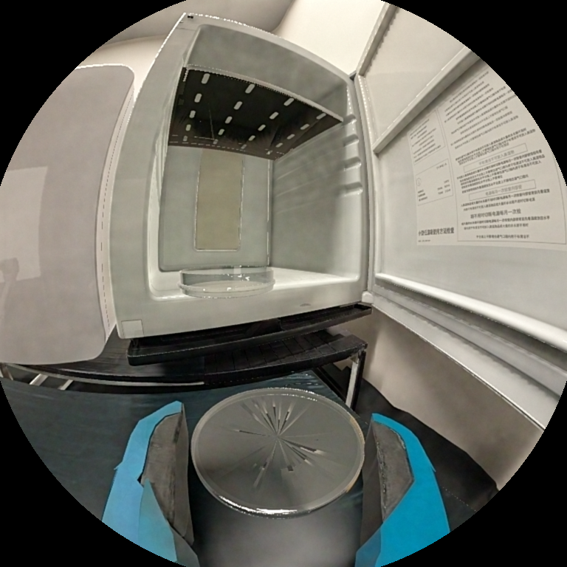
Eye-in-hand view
Identify the one closer to the camera: the petri dish at pixel (250, 435) or point (247, 341). Closer: the petri dish at pixel (250, 435)
Please verify whether the lens is less than 12 centimetres from point (342, 301). Answer yes or no. No.
What's nearer the camera in this picture, point (122, 263) or point (330, 267)? Going with point (122, 263).
